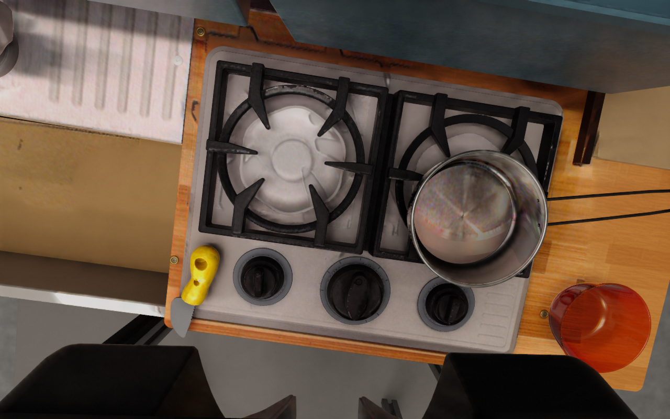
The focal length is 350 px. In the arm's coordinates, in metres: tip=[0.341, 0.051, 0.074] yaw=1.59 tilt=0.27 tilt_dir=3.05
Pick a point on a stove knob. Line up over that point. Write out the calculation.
Stove knob: at (361, 292)
Going straight down, the gripper lands at: (326, 283)
Error right in the image ≈ 0.029 m
Error up in the image ≈ -0.001 m
Image right, in the arm's axes = (cos(yaw), sin(yaw)) = (cos(1.59), sin(1.59)) = (-0.019, 1.000)
Image up, in the arm's axes = (-sin(yaw), cos(yaw)) = (-1.000, -0.019)
Move = error right * image right + error up * image up = 0.029 * (-0.019, 1.000) + (-0.001) * (-1.000, -0.019) = (0.000, 0.029) m
Target = tip + move = (0.341, 0.051) + (0.000, 0.029) = (0.341, 0.080) m
Distance to move = sqrt(0.000^2 + 0.029^2) = 0.029 m
Lined up before moving (within 0.02 m)? 0.029 >= 0.02, so no
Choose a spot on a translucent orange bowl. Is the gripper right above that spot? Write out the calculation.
Translucent orange bowl: at (615, 320)
Going straight down, the gripper lands at: (326, 283)
Error right in the image ≈ 0.261 m
Error up in the image ≈ -0.028 m
Image right, in the arm's axes = (cos(yaw), sin(yaw)) = (cos(1.59), sin(1.59)) = (-0.019, 1.000)
Image up, in the arm's axes = (-sin(yaw), cos(yaw)) = (-1.000, -0.019)
Move = error right * image right + error up * image up = 0.261 * (-0.019, 1.000) + (-0.028) * (-1.000, -0.019) = (0.023, 0.262) m
Target = tip + move = (0.341, 0.051) + (0.023, 0.262) = (0.364, 0.313) m
Distance to move = sqrt(0.023^2 + 0.262^2) = 0.263 m
Lined up (within 0.02 m)? 0.263 >= 0.02, so no
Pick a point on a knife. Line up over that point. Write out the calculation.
Knife: at (180, 311)
Going straight down, the gripper lands at: (326, 283)
Error right in the image ≈ -0.123 m
Error up in the image ≈ -0.025 m
Image right, in the arm's axes = (cos(yaw), sin(yaw)) = (cos(1.59), sin(1.59)) = (-0.019, 1.000)
Image up, in the arm's axes = (-sin(yaw), cos(yaw)) = (-1.000, -0.019)
Move = error right * image right + error up * image up = -0.123 * (-0.019, 1.000) + (-0.025) * (-1.000, -0.019) = (0.027, -0.123) m
Target = tip + move = (0.341, 0.051) + (0.027, -0.123) = (0.368, -0.072) m
Distance to move = sqrt(0.027^2 + (-0.123)^2) = 0.126 m
Lined up before moving (within 0.02 m)? 0.126 >= 0.02, so no
